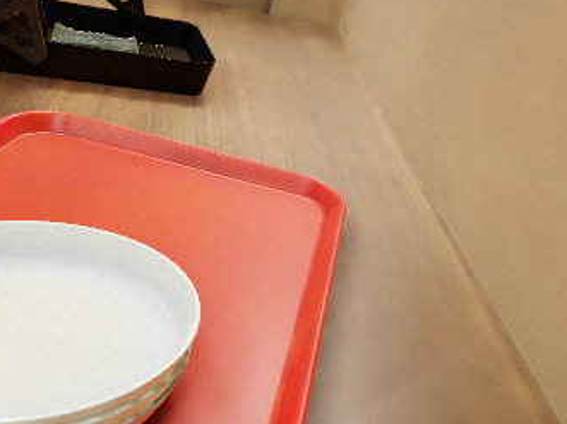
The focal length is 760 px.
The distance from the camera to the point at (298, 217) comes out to 643 millimeters.
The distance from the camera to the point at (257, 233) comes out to 603 millimeters.
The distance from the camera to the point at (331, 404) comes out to 444 millimeters.
